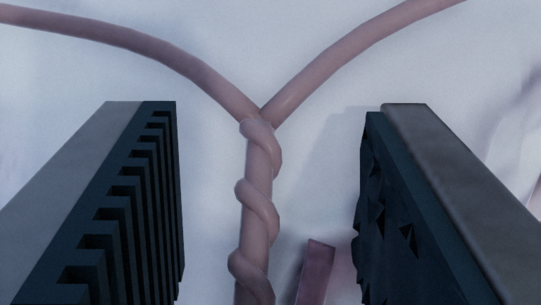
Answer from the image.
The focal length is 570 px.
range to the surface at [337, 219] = 77 mm
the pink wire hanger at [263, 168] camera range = 72 mm
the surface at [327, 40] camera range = 91 mm
